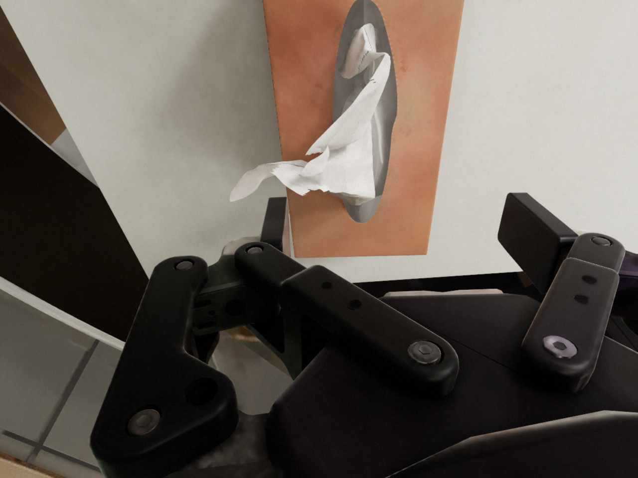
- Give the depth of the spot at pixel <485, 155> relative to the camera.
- 16.5 in
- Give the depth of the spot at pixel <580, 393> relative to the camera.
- 2.8 in
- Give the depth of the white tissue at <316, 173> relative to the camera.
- 7.4 in
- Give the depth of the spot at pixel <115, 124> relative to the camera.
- 16.0 in
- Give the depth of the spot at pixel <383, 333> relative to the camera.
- 3.1 in
